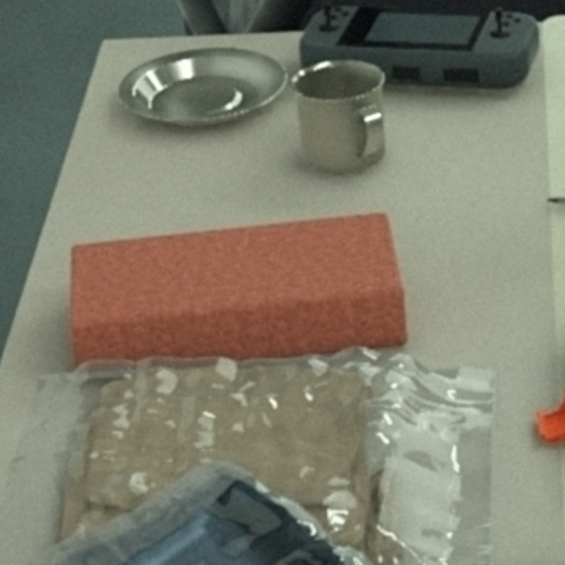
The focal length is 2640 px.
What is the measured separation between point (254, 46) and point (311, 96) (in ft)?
0.667

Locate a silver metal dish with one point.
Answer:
(197,72)

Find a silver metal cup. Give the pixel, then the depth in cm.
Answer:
(337,121), 198.0 cm

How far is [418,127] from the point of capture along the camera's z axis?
2.063m

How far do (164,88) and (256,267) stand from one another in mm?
406

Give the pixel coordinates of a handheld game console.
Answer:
(508, 43)

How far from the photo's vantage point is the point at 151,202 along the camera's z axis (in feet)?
6.531

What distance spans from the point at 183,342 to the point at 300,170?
29.5cm

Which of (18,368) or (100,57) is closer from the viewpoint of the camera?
(18,368)

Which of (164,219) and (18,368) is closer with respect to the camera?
(18,368)

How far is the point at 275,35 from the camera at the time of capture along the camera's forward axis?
223.9 centimetres

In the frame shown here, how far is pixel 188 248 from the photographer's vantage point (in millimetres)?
1826

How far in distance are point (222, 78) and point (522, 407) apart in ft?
1.876

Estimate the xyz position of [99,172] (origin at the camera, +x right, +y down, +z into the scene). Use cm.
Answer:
(-14.1, -8.5, 204.2)

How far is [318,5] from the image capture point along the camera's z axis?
9.723 feet

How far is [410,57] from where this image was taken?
2.103 m

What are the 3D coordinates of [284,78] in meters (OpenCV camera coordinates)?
(0.002, -0.164, 2.124)

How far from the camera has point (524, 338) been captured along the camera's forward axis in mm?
1771

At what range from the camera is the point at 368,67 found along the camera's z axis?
2018mm

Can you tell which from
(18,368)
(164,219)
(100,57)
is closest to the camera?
(18,368)
